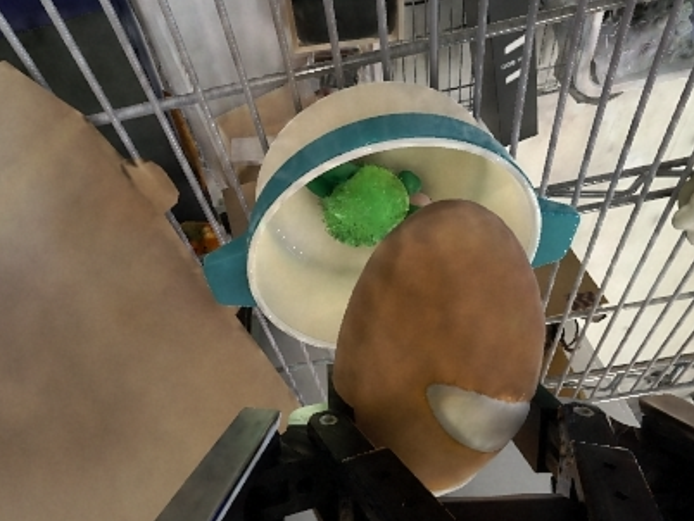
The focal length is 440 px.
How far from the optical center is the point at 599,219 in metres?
0.276

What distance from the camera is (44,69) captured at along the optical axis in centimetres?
51.6

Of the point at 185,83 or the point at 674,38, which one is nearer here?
the point at 185,83

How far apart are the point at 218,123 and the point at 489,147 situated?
1.725ft

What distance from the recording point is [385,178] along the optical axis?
0.690ft

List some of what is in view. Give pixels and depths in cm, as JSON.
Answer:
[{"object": "brown ovoid", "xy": [461, 299], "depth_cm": 10.2}]

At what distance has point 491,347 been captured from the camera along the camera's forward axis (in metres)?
0.106

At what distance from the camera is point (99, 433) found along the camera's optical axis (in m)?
0.213

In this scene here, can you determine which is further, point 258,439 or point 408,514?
point 258,439

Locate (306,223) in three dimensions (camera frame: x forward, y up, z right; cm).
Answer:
(24.3, 2.0, -2.3)

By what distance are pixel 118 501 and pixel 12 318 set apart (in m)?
0.119

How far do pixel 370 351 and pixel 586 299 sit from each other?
0.860 metres

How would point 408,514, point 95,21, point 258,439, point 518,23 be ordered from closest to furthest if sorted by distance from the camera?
point 408,514 → point 258,439 → point 518,23 → point 95,21

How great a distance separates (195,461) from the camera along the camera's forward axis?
278 mm

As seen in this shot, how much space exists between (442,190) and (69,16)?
0.496 metres

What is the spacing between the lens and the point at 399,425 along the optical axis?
0.379 ft

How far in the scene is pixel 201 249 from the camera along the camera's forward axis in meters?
0.680

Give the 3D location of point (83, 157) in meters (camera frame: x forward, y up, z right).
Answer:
(0.191, 0.045, -0.115)
